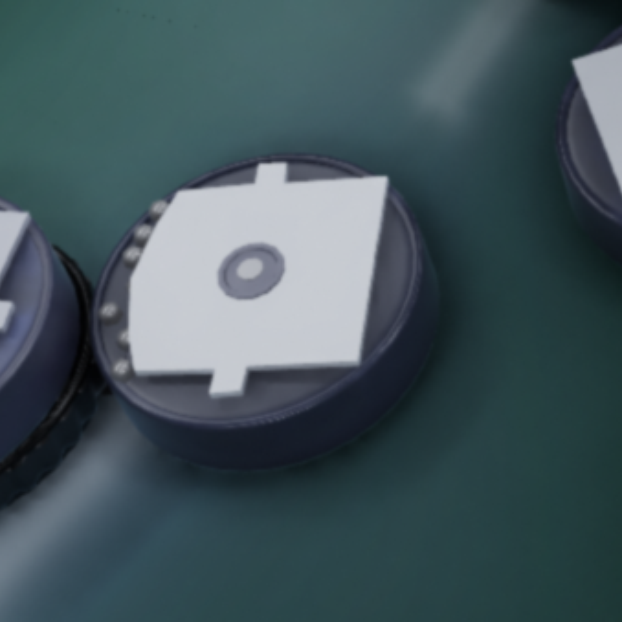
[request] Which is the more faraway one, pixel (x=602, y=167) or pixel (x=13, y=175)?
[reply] pixel (x=13, y=175)
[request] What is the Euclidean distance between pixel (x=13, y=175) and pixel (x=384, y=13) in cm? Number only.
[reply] 7.3
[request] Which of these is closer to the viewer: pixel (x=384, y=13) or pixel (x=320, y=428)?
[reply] pixel (x=320, y=428)
